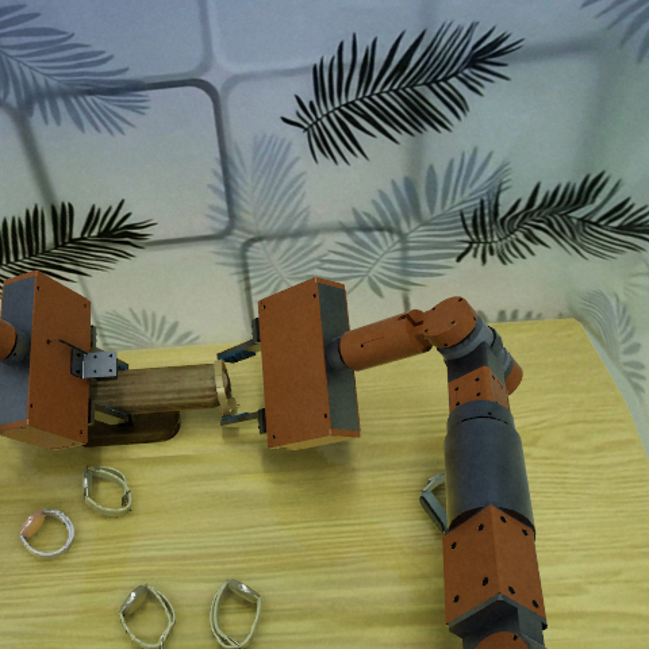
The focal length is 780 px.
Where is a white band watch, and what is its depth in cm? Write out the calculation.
Location: (34, 523)
Edges: (29, 515), (66, 552)
Apparent size = √((66 - 29)² + (552 - 515)²) = 52 px
Actual size ≈ 5.6 cm
Distance = focal length · actual size / apparent size = 780 · 5.6 / 52 = 84.0 cm
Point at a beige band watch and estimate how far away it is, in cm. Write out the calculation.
Location: (130, 606)
Edges: (127, 596), (167, 636)
Apparent size = √((167 - 127)² + (636 - 596)²) = 57 px
Actual size ≈ 5.3 cm
Distance = focal length · actual size / apparent size = 780 · 5.3 / 57 = 72.5 cm
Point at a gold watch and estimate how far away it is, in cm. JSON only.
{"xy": [226, 409], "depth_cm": 85.4}
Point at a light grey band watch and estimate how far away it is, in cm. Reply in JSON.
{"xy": [433, 506], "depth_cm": 79.4}
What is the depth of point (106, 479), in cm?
87.4
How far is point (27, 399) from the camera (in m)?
0.711
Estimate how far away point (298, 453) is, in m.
0.874
